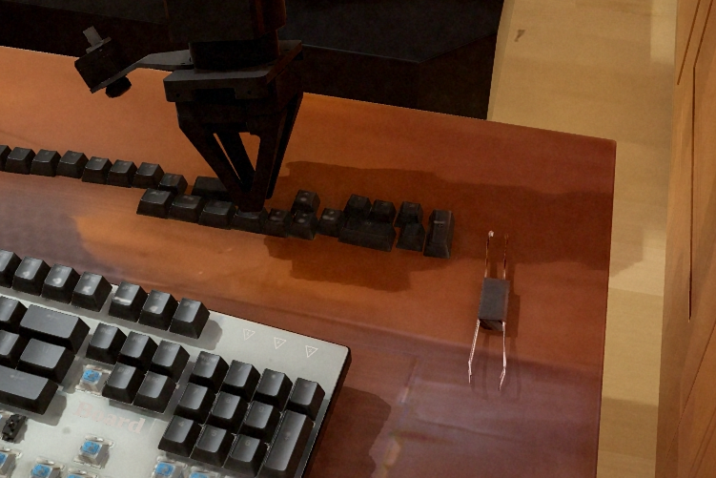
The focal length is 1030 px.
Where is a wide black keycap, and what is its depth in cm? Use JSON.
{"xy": [10, 381], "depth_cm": 57.2}
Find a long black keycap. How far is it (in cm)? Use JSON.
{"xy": [439, 228], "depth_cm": 71.0}
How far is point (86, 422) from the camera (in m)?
0.573
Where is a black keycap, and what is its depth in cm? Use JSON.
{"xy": [209, 218], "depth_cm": 70.9}
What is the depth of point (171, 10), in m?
0.622
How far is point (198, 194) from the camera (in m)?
0.724
